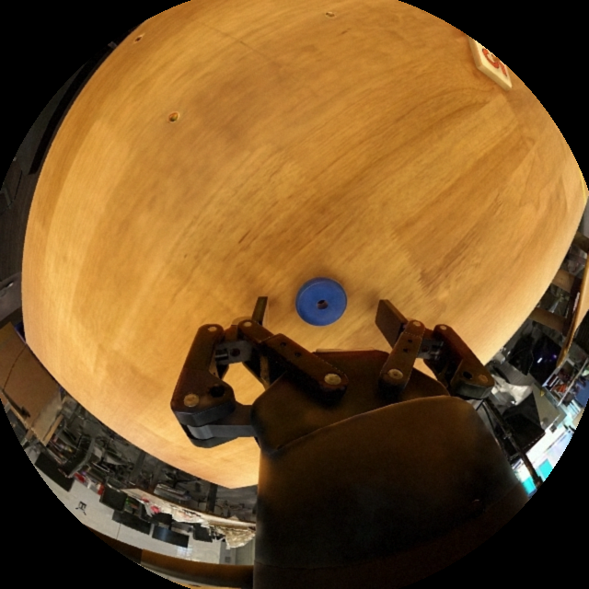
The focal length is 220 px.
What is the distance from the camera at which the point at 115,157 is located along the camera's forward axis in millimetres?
106

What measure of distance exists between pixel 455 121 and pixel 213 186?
20.5 cm

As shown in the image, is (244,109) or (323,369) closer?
(323,369)

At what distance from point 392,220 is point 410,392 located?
0.12 metres

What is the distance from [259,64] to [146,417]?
42.7cm

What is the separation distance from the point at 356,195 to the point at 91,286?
0.26m

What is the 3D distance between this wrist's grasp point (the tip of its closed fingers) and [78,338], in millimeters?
307

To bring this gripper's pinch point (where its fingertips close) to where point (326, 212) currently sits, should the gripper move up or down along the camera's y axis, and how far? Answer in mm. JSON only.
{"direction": "up", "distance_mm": 63}

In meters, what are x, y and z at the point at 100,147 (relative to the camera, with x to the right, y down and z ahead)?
(-0.166, -0.126, 0.099)

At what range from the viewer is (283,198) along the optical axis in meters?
0.13

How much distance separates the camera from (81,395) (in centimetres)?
22.8

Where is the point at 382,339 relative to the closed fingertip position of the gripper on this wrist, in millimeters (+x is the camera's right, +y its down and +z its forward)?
(58, 34, 11)

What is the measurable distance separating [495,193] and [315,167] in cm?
18.2

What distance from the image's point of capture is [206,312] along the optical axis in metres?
0.17

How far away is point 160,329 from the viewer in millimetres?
171

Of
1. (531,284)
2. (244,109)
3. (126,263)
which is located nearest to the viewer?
(244,109)

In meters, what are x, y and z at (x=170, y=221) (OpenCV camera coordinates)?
(-0.091, -0.054, 0.134)

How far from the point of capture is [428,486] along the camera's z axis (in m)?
0.02

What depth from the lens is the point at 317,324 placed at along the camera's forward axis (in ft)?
0.52

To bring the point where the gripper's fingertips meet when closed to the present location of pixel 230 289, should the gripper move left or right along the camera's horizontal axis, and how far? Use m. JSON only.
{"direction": "left", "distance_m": 0.071}

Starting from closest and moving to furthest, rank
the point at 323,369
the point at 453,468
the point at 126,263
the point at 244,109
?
1. the point at 453,468
2. the point at 323,369
3. the point at 244,109
4. the point at 126,263

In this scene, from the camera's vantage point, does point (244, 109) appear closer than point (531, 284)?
Yes

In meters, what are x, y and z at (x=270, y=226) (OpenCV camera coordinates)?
(-0.017, -0.046, 0.140)

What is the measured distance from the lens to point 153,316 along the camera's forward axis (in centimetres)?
16.5

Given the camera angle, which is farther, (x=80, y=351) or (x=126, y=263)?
(x=80, y=351)

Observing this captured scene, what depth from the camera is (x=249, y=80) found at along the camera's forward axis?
0.09 metres

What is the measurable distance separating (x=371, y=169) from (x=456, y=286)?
13.4 centimetres
